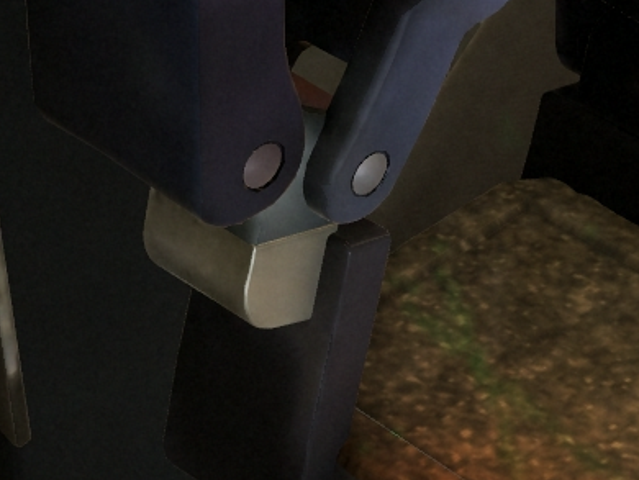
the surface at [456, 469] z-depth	328 mm
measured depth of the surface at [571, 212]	361 mm
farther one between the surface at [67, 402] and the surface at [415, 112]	the surface at [67, 402]
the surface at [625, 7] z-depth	354 mm
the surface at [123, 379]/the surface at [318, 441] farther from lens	the surface at [123, 379]
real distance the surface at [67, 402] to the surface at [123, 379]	17 mm
